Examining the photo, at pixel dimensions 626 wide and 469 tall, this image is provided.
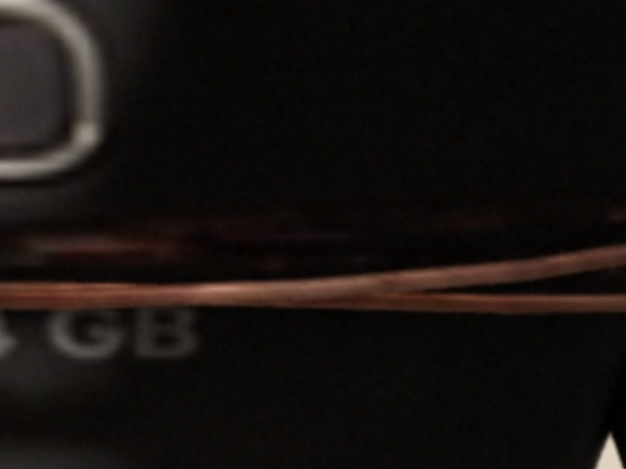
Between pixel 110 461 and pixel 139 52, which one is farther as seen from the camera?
pixel 110 461

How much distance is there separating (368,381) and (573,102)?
0.98 inches

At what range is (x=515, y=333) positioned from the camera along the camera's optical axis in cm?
7.5

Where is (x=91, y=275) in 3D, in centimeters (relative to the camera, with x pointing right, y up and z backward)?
(-1.4, -0.3, -6.9)

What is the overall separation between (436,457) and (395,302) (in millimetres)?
20

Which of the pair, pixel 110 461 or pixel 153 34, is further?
pixel 110 461

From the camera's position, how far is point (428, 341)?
75mm

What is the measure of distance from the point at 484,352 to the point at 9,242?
32mm

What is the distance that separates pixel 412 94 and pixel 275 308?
0.059 ft

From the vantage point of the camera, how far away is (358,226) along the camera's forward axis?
0.068m

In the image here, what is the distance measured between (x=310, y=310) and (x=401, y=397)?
0.036 feet

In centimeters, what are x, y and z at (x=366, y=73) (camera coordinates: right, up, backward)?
(0.3, 0.9, -6.1)

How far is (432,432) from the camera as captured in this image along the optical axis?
0.269 feet

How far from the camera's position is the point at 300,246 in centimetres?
6.9

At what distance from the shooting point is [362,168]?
0.213 ft

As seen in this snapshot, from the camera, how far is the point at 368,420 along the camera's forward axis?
80 mm

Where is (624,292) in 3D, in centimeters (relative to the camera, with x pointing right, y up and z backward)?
(2.0, -0.4, -7.4)

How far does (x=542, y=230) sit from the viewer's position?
0.228 ft

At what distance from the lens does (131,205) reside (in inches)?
2.58
